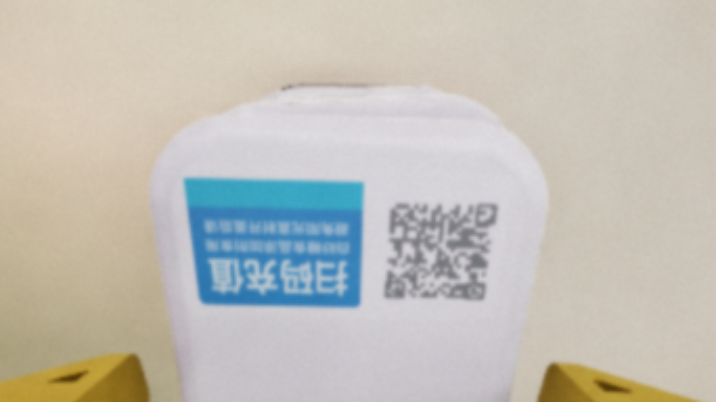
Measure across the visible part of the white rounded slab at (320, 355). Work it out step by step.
Actual size ≈ 5.7 cm
Endpoints: (174, 353), (519, 358)
Apparent size = √((519 − 174)² + (358 − 353)²) = 345 px
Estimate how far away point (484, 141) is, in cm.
6.5
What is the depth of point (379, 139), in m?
0.07
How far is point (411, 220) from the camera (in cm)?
6.9
